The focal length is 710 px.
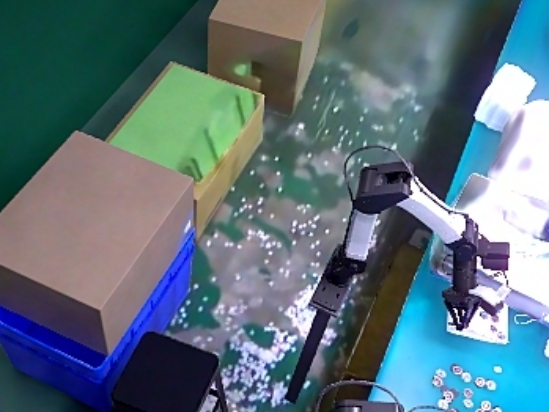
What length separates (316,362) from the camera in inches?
102.19

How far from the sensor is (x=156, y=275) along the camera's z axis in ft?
7.390

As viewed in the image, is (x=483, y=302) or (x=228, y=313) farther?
(x=228, y=313)

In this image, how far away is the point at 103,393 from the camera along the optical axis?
2.257 metres

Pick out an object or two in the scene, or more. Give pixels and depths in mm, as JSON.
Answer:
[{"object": "stool", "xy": [165, 375], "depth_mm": 2033}]

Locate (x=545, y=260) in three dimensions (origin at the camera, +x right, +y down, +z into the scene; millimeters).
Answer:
(720, 145, 1879)

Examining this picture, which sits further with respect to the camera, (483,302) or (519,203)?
(519,203)

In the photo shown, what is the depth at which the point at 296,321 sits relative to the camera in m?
2.695

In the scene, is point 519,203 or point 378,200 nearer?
point 378,200

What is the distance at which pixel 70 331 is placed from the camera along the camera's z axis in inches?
82.86

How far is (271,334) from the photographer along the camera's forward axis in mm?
2652

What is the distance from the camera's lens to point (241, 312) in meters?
2.699

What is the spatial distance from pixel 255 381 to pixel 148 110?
117.3 cm

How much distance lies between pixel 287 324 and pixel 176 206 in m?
0.757

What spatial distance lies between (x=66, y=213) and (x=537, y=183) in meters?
1.385

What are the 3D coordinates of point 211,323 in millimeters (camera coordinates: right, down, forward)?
(-236, 441, 2658)

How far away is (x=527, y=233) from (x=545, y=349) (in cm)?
31.6

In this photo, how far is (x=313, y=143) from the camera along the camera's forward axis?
10.800ft
